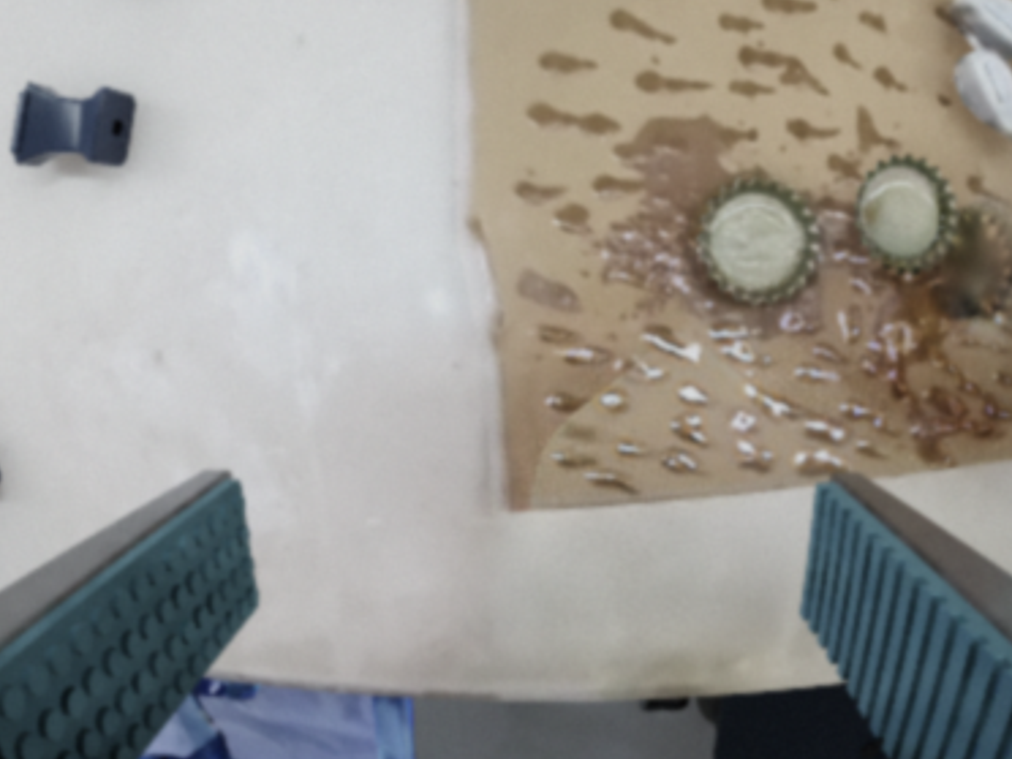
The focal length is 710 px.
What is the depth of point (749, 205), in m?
0.165
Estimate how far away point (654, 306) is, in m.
0.174
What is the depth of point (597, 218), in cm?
17.0
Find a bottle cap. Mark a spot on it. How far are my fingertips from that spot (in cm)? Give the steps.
Where the fingertips would meet: pixel (529, 520), depth ≈ 11.5 cm
Bottle cap: pixel (752, 227), depth ≈ 16.6 cm
Ahead = object depth − fingertip depth = 16.6 − 11.5 = 5.1 cm
Right of the fingertips ≈ 5.2 cm
Down from the fingertips ≈ -6.1 cm
Straight-line distance = √(ahead² + right² + down²) = √(5.1² + 5.2² + (-6.1)²) = 9.5 cm
